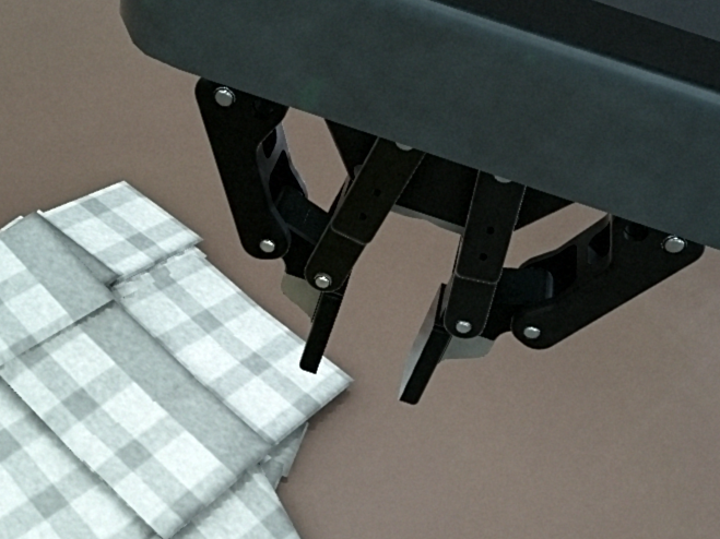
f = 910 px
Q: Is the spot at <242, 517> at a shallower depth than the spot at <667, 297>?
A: yes
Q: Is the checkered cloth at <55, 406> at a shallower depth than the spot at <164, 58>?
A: no
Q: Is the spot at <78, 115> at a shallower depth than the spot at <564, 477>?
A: no
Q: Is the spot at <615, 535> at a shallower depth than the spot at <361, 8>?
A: no
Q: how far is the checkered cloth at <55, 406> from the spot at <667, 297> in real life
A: 439 millimeters
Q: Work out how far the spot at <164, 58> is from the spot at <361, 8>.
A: 33 millimeters
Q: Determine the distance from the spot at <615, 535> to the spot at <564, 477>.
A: 41 millimeters
